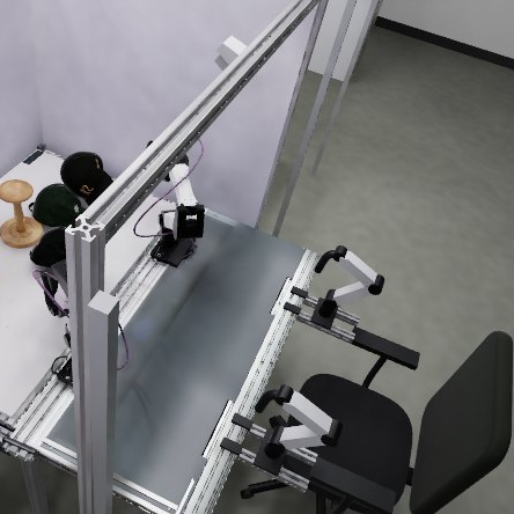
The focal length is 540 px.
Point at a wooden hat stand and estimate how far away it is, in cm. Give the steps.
Position in the image: (12, 229)
Edges: (17, 179), (21, 248)
Span in pixels = sqrt((21 - 17)**2 + (248 - 179)**2) = 69 px
True span ~ 25.4 cm
Depth = focal length * true span / span in pixels = 540 * 25.4 / 69 = 198.8 cm
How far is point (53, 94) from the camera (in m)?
2.24
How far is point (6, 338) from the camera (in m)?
1.73
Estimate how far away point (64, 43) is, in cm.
205.3
